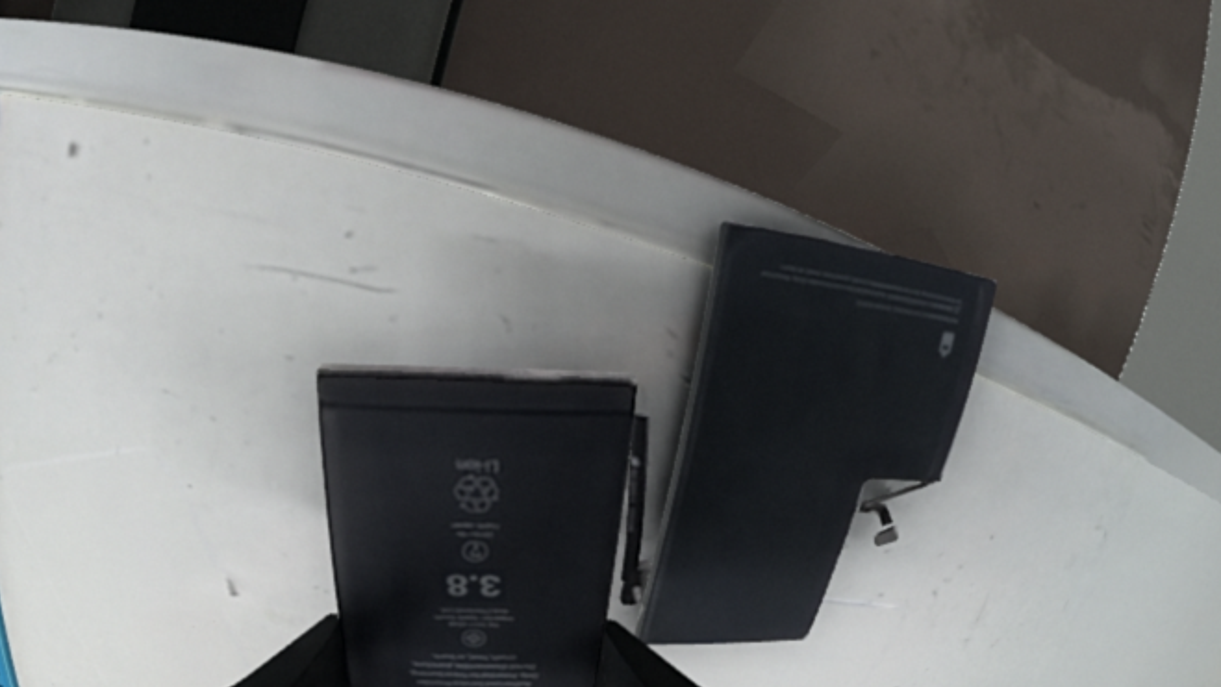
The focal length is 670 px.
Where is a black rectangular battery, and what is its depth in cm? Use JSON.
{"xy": [467, 530], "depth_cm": 9.4}
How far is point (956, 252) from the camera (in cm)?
88.2
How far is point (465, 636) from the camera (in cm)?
10.1
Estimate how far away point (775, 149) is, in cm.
82.3
